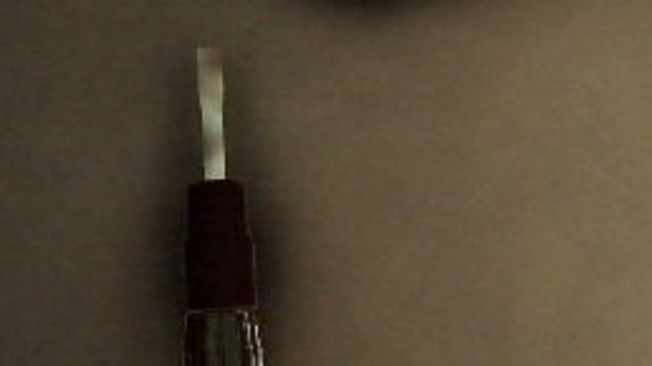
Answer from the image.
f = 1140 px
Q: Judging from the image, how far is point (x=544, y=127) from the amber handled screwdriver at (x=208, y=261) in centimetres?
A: 6.1cm
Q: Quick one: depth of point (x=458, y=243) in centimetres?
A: 18.7cm
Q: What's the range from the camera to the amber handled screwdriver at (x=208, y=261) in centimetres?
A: 17.0cm
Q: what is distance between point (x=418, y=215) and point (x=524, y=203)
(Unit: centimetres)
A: 1.7cm
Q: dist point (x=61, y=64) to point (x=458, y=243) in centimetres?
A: 7.1cm
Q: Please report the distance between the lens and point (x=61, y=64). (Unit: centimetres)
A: 18.5cm
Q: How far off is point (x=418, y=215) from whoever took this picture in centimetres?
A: 18.7cm
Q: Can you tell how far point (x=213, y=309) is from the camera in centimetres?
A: 17.0cm
